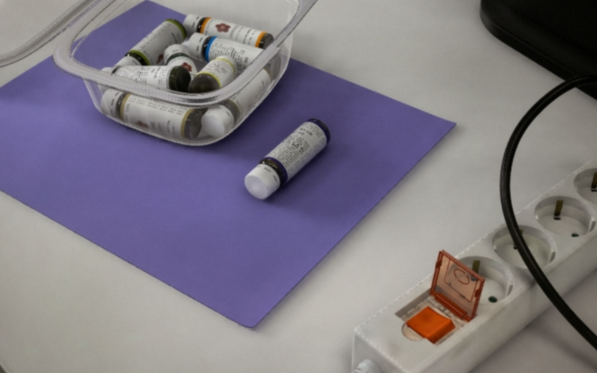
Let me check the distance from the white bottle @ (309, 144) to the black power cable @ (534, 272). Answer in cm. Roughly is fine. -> ~21 centimeters
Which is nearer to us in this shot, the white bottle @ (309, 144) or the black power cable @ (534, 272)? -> The black power cable
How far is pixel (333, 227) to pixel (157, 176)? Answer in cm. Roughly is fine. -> ~14 centimeters
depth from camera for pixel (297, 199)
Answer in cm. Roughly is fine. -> ~70 centimeters
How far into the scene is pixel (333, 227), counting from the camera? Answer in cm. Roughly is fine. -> ~68 centimeters
